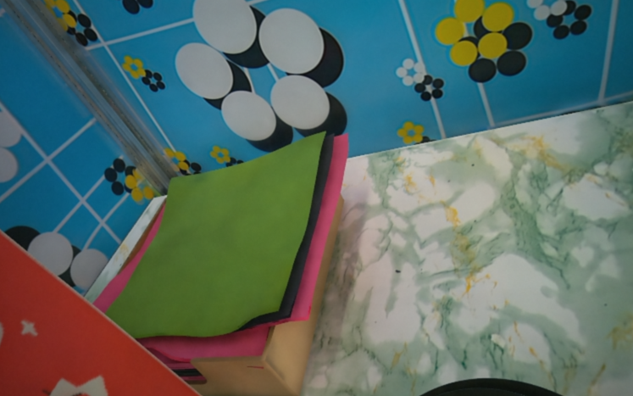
- What is the distance between the surface at (401, 371) and the green sheet @ (226, 220), measured point to point in mm?
- approximately 203 millimeters
- Compare the depth of the green sheet @ (226, 220) and the surface at (593, 395); which is closer to the camera?
- the surface at (593, 395)
- Need depth of the surface at (119, 353) from the camera. Give it in mm.
- approximately 266 millimeters
- Say the depth of the surface at (508, 138). Give it in mm.
- approximately 443 millimeters
